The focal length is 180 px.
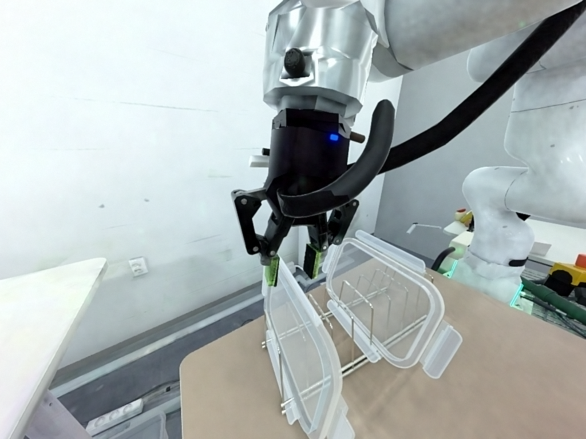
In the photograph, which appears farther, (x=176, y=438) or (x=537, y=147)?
(x=176, y=438)

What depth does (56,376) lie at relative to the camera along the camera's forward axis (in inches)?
39.66

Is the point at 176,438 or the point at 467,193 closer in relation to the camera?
the point at 467,193

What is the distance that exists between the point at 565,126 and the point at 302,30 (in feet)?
1.930

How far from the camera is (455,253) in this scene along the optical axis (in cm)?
73.3

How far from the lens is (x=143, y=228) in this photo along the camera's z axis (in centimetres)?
104.0

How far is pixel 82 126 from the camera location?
0.798 m

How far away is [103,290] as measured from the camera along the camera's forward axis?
1.018 metres

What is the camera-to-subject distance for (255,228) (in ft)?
4.853

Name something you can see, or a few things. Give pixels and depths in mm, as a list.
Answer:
- power strip (127,411): 853 mm
- wire lid rack (349,371): 263 mm

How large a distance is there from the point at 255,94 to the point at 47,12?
2.788 ft

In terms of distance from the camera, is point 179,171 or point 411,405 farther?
point 179,171

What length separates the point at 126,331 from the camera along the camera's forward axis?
1148 mm

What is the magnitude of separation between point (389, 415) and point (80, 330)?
5.259 feet

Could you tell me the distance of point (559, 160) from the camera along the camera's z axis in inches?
14.23

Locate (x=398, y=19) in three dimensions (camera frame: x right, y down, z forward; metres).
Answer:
(0.083, -0.158, 0.139)

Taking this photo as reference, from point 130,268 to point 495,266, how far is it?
1648 mm

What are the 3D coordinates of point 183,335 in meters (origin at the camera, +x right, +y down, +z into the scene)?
(-0.752, 0.800, 1.216)
